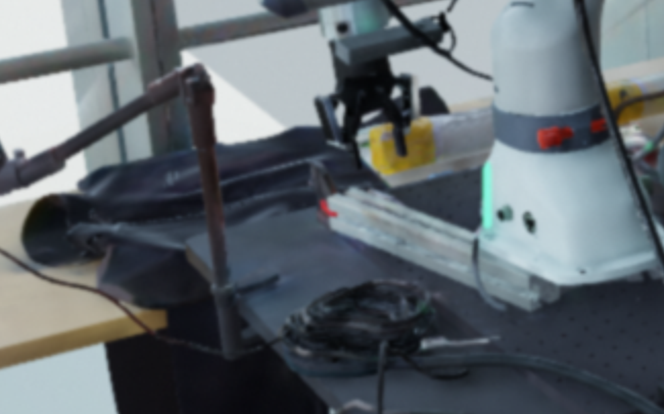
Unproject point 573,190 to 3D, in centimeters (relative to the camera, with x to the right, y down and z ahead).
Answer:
(23.5, -1.6, 176.7)

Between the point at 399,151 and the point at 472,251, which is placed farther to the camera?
the point at 399,151

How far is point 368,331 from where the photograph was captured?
69.33 inches

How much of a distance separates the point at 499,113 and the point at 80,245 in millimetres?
719

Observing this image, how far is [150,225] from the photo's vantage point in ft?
7.827

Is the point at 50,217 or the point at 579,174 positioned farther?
the point at 50,217

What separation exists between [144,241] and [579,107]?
0.694m

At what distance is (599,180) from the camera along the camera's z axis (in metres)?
1.774

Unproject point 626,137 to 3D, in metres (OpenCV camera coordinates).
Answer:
(0.347, -0.082, 2.130)

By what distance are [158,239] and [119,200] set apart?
6.56 inches

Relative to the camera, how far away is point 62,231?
2.423 meters

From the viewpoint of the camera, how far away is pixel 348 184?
246.4 cm

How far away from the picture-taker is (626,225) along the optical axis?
176.5 centimetres

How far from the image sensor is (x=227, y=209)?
7.944ft

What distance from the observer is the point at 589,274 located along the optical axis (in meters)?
1.746

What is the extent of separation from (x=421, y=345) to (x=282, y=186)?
73.3cm

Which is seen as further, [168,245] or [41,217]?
[41,217]

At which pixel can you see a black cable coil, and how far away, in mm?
(305, 345), 1792 mm
